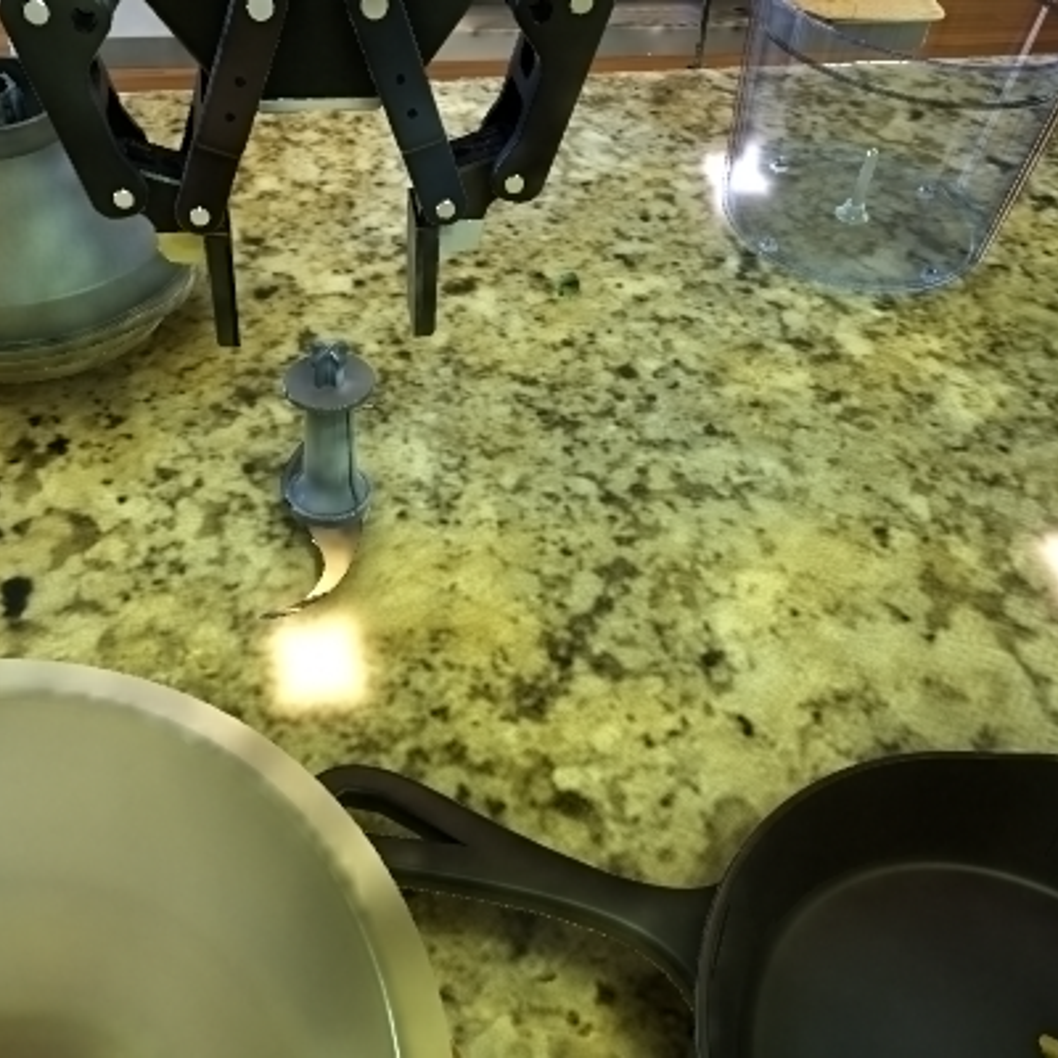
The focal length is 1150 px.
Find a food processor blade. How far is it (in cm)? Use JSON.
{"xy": [321, 506], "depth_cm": 36.8}
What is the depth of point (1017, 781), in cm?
29.6
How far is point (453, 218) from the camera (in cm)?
30.3
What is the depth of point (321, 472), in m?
0.360
